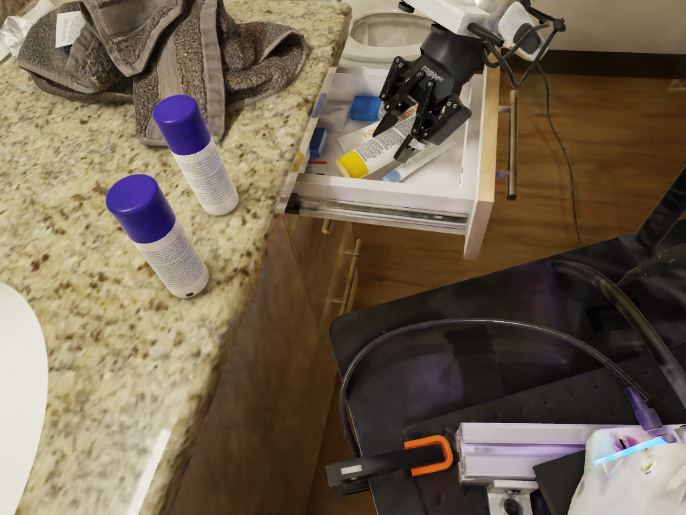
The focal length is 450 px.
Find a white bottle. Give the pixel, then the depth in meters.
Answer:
[187, 281], 0.379 meters

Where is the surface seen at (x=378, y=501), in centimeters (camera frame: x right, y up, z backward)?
(3.1, -21.6, -40.0)

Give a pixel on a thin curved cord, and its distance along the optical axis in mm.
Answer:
(621, 375), 358 mm

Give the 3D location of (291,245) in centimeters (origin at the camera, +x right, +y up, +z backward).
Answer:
(-7.2, 1.6, -63.5)

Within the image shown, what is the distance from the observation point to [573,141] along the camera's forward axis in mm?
1616

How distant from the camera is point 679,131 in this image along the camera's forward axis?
160.0 centimetres

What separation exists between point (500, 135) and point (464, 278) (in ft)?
2.118

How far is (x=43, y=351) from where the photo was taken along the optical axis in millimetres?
481

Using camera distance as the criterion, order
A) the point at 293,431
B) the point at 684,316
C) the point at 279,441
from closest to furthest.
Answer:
the point at 684,316 < the point at 279,441 < the point at 293,431

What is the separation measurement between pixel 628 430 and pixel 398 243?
109.6 centimetres

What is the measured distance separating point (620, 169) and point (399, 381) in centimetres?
144.5

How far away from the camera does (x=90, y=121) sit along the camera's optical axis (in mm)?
560

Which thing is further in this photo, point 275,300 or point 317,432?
point 317,432

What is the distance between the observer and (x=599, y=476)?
0.318 meters

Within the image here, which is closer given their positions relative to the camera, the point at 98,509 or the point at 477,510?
the point at 98,509

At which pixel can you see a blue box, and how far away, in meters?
(370, 104), 0.695 meters

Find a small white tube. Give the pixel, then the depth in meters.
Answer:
(426, 151), 0.641 meters

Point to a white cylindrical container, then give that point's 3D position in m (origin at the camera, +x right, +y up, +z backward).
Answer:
[221,191], at (-0.115, 0.062, -0.425)

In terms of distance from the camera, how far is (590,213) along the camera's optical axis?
4.698 ft

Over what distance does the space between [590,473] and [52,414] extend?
41.0 centimetres

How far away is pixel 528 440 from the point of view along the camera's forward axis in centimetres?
36.6

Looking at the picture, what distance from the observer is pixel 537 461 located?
0.357 m
